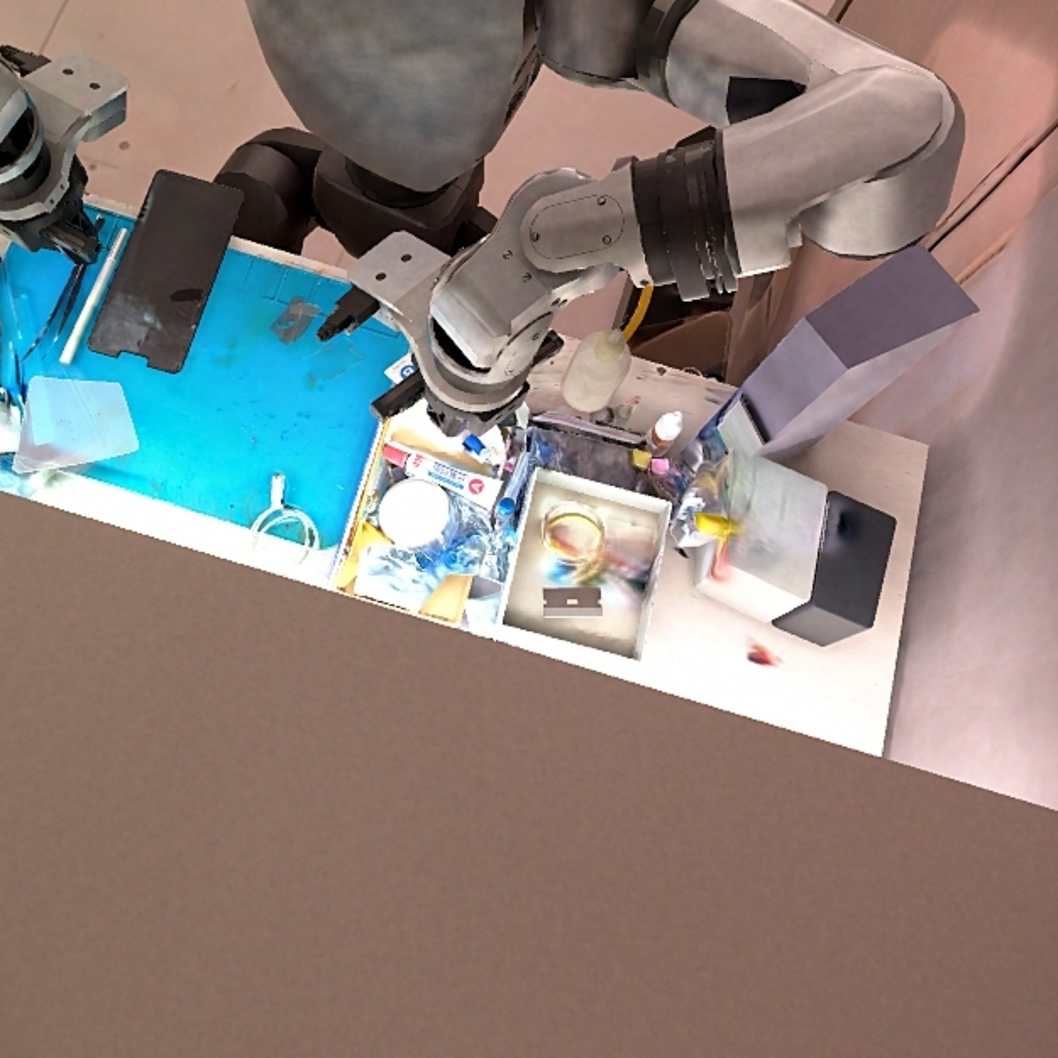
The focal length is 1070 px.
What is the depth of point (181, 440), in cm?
74.8
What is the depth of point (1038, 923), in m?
0.417
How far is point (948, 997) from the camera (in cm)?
40.6
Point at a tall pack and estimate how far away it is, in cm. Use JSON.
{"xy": [906, 288], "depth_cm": 58.4}
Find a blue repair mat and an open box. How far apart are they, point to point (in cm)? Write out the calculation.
Blue repair mat: pixel (283, 417), depth ≈ 75.9 cm
Open box: pixel (632, 561), depth ≈ 71.3 cm
Difference in the image plane ≈ 25.8 cm
Depth difference = 75.9 − 71.3 = 4.6 cm
Distance = √(difference in the image plane² + depth difference²) = √(25.8² + 4.6²) = 26.2 cm
